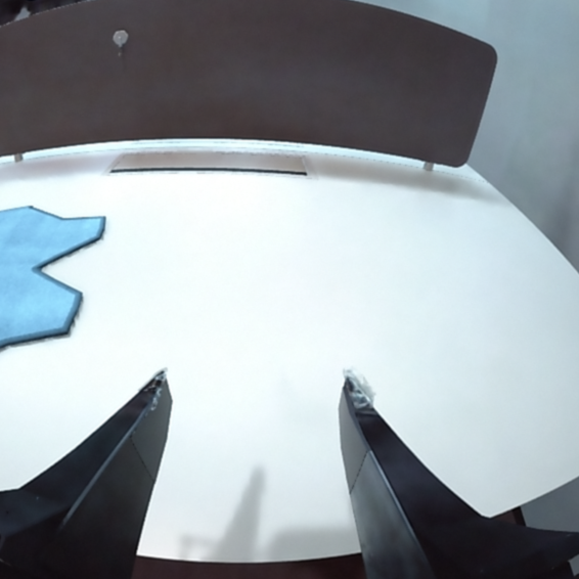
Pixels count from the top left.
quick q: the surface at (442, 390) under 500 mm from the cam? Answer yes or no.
yes
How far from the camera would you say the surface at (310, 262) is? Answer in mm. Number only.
390
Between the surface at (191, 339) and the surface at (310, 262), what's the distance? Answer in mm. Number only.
169
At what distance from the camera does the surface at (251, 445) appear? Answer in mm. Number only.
222
